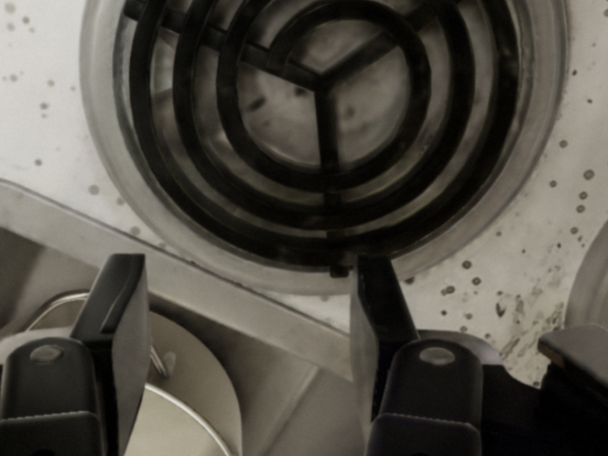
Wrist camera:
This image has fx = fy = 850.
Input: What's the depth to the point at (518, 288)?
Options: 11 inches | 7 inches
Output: 11 inches
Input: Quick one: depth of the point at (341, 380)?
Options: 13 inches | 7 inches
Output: 13 inches
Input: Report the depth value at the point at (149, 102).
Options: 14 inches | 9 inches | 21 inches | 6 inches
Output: 9 inches
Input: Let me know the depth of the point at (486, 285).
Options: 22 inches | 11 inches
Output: 11 inches
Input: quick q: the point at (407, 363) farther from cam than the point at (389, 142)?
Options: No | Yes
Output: No
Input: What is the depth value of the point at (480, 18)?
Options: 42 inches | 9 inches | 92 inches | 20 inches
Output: 9 inches
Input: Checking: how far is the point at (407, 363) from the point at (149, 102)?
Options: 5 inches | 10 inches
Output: 5 inches
